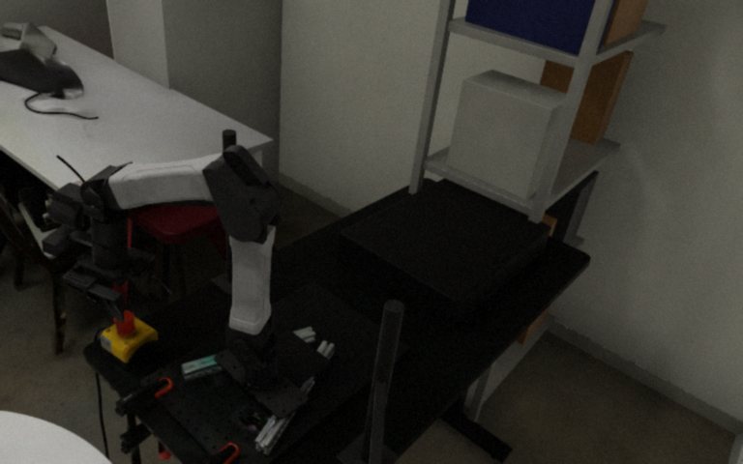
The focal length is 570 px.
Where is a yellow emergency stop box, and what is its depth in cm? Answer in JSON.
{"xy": [131, 354], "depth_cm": 108.5}
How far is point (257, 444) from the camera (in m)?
0.963
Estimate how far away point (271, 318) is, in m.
1.014
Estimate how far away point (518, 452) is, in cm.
201.6
